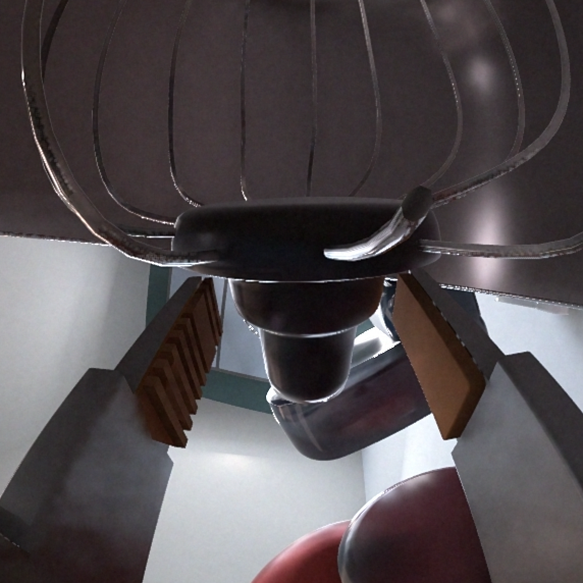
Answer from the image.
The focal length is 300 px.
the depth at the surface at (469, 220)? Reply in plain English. Its depth is about 0.121 m.
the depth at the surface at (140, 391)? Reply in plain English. Its depth is about 0.039 m.
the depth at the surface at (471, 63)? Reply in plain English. Its depth is about 0.100 m.
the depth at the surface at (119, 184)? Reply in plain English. Its depth is about 0.123 m.
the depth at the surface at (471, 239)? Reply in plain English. Its depth is about 0.121 m.
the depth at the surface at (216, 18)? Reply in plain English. Its depth is about 0.113 m.
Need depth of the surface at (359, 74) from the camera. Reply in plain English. Approximately 0.139 m.
